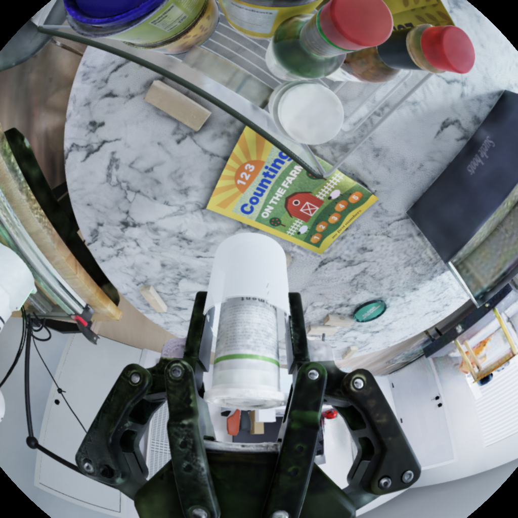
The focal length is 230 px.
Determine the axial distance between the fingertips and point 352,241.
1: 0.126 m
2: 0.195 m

2: 0.195 m

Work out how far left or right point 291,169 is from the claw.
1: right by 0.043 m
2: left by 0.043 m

1: right by 0.043 m

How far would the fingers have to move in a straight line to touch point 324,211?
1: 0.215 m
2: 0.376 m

1: 0.215 m

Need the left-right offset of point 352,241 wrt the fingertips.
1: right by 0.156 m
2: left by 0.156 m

1: right by 0.156 m

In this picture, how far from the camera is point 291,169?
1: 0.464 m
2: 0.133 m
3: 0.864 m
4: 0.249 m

4: 0.249 m

